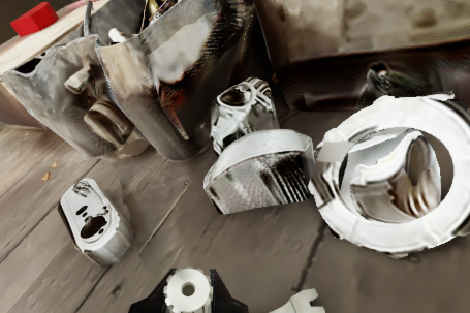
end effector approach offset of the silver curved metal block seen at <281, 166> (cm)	10.0
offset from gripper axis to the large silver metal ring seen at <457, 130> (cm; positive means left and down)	[-14.5, -5.9]
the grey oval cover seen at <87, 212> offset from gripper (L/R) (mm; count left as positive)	120
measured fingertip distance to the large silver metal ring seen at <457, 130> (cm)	16.4
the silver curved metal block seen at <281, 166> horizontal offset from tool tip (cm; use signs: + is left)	-6.2
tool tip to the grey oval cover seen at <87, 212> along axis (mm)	175
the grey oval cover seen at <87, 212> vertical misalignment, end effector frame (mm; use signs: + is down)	43
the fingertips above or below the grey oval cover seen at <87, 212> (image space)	below
